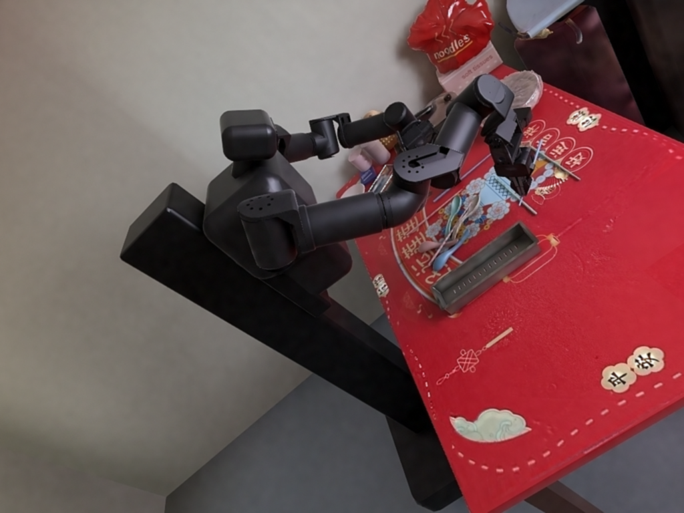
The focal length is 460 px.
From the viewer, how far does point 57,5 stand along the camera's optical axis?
4.755 ft

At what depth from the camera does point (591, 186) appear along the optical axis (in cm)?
111.3

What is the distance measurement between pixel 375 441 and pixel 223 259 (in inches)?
52.89

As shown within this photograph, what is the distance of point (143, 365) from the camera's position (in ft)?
7.52

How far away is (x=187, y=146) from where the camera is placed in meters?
1.77

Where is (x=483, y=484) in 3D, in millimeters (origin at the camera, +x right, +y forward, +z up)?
(277, 893, -447)

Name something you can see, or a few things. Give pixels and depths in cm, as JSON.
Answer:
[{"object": "utensil caddy", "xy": [445, 296], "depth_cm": 122.8}, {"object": "red noodle bag", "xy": [468, 25], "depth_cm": 157.1}]

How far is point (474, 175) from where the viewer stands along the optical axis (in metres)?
1.43

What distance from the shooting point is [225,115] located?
0.99 m

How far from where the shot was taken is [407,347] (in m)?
1.22

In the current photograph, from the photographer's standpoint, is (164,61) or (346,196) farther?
(346,196)

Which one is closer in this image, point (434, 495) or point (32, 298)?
point (434, 495)

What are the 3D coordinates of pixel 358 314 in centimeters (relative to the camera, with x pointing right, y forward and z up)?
(8.8, 244.7, -31.0)

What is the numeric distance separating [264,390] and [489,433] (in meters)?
1.85

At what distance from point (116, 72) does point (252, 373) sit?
5.235 feet

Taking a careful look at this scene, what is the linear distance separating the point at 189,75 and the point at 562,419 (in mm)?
1571

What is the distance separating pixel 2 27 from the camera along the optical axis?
1.45 meters

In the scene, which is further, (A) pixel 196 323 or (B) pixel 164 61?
(A) pixel 196 323
